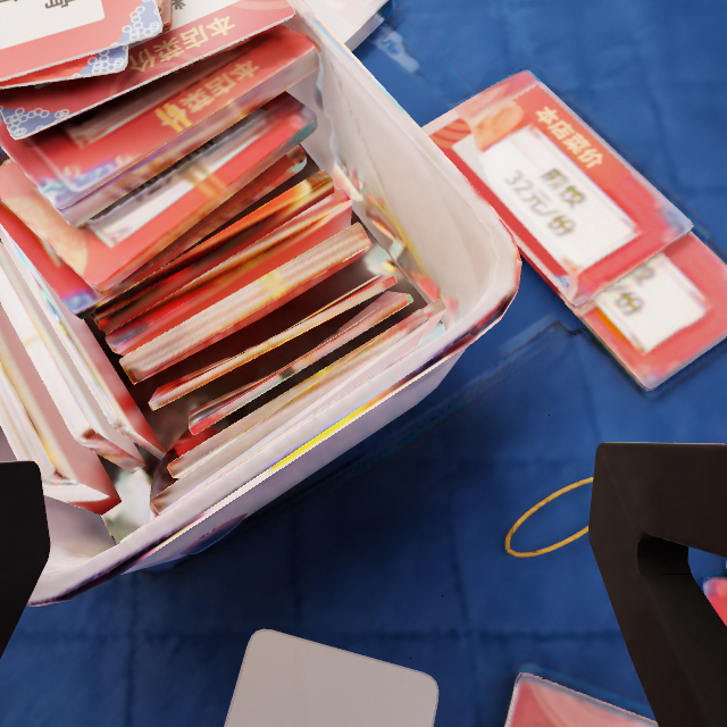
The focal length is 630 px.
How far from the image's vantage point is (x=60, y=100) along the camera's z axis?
0.586ft

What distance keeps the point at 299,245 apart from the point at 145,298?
0.05 m

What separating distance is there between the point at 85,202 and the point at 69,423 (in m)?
0.06

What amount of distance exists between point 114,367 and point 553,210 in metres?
0.17

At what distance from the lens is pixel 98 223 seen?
0.18 metres

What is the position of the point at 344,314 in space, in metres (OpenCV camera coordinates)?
(-0.006, -0.017, 0.218)

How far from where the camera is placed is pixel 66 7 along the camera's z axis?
175 mm

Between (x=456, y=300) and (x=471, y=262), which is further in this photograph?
(x=456, y=300)

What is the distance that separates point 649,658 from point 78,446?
0.17m

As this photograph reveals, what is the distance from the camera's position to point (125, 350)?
0.640ft

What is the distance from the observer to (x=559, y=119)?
0.26 meters

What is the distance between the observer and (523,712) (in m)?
0.18

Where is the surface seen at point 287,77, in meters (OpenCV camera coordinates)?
(-0.023, -0.086, 0.190)

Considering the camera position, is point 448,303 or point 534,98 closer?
point 448,303

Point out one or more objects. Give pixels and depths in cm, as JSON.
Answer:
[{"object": "red price card", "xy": [92, 64], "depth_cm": 16.9}]

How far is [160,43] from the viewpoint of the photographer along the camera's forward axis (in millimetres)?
185

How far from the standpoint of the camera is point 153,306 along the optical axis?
0.19m

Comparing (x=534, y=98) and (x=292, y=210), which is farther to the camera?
(x=534, y=98)
